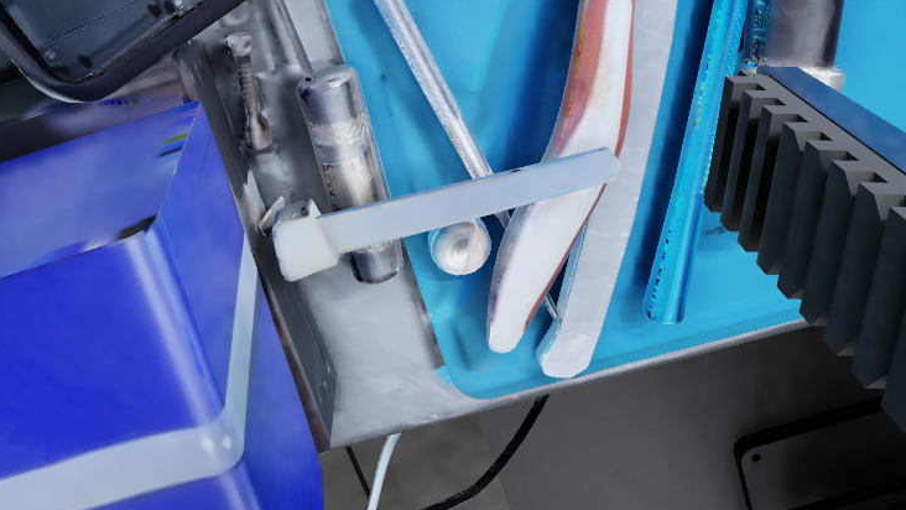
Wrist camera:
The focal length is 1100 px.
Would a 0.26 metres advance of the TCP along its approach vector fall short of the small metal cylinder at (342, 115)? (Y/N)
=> N
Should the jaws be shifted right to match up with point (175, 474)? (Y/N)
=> N
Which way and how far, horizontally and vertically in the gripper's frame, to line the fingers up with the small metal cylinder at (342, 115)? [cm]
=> 1.3 right, 3.4 down
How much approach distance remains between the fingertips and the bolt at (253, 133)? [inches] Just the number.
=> 4.3
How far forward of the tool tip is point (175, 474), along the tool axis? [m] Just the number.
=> 0.030
